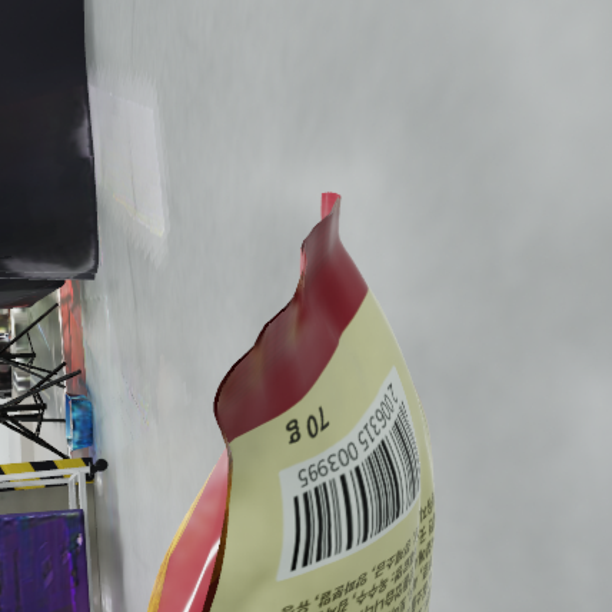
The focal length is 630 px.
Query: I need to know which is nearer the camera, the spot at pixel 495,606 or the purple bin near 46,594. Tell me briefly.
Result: Pretty sure it's the spot at pixel 495,606.
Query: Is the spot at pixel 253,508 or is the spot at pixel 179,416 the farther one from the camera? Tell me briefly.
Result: It would be the spot at pixel 179,416.
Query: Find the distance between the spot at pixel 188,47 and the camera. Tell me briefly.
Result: Its depth is about 111.4 centimeters.
